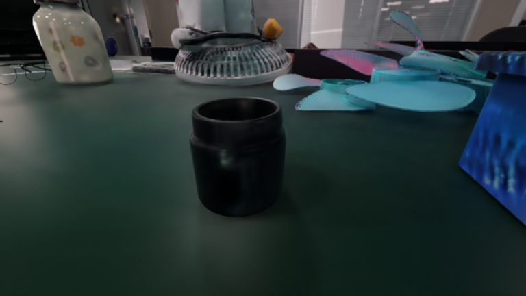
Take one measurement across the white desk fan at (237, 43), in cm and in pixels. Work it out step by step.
Real size ≈ 17.8 cm
Edge pixels: (172, 43), (278, 43)
Size in pixels = 278 - 172 = 106 px
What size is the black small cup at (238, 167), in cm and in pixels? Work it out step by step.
Real size ≈ 5.0 cm
Edge pixels: (238, 96), (238, 217)
Size in pixels = 217 - 96 = 121 px
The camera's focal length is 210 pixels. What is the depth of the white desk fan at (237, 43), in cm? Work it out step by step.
Depth = focal length * real size / size in pixels = 210 * 17.8 / 106 = 35.3 cm
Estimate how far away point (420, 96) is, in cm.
17.2
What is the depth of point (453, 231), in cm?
7.1
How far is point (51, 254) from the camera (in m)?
0.062
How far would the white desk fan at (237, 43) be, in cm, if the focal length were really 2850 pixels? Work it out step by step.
Depth = focal length * real size / size in pixels = 2850 * 17.8 / 106 = 478.6 cm
